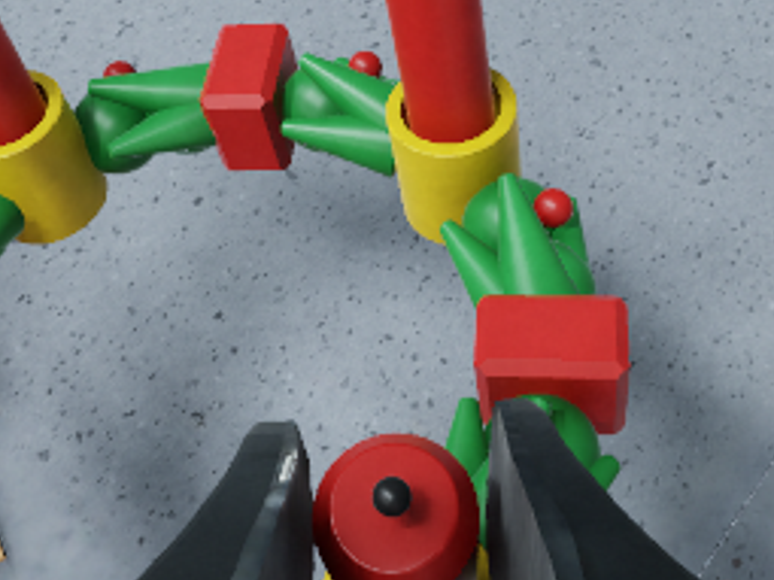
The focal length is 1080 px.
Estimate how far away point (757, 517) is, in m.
0.261
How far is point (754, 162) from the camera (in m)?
0.307
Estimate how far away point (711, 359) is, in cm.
28.0
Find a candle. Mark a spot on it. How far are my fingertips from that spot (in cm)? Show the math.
Where the fingertips would meet: pixel (402, 476), depth: about 12.0 cm
Candle: pixel (362, 511), depth: about 10.0 cm
Forward = object depth - fingertip depth = 10.0 - 12.0 = -2.0 cm
Right of the fingertips: about -0.4 cm
Down from the fingertips: about -0.2 cm
Total distance = sqrt(forward^2 + right^2 + down^2) = sqrt((-2.0)^2 + (-0.4)^2 + (-0.2)^2) = 2.0 cm
